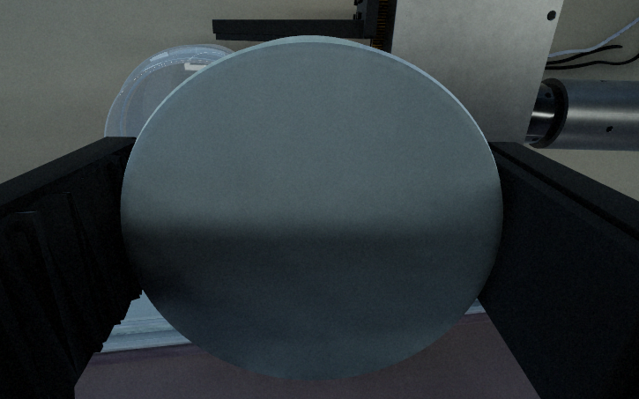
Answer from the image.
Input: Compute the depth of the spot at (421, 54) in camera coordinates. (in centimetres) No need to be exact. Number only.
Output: 19
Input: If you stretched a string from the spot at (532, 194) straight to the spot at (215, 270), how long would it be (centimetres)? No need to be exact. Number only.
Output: 5
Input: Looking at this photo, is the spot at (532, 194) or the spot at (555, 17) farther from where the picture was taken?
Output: spot at (555, 17)
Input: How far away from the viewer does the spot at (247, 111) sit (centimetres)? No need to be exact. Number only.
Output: 6
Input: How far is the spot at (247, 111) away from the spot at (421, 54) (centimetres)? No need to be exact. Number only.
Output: 16
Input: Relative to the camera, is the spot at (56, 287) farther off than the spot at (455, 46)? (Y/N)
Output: N.
